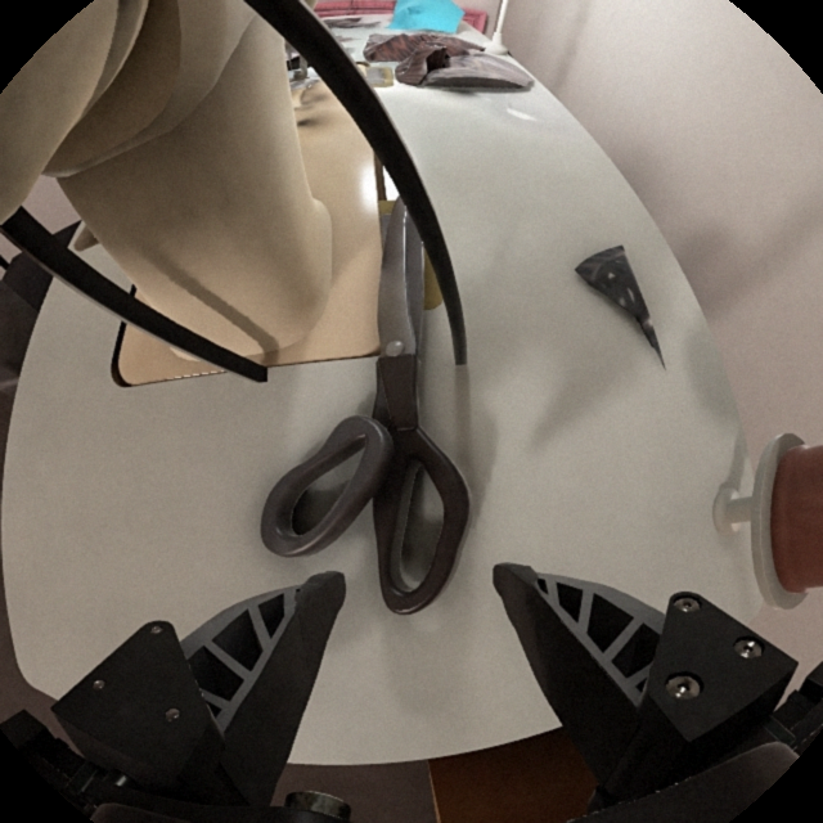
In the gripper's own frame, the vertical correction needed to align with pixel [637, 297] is 13.1 centimetres up.
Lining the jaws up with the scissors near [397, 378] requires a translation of 0.5 centimetres left and 7.3 centimetres up.
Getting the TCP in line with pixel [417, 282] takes 0.4 centimetres right and 12.6 centimetres up.
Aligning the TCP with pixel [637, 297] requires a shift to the right.
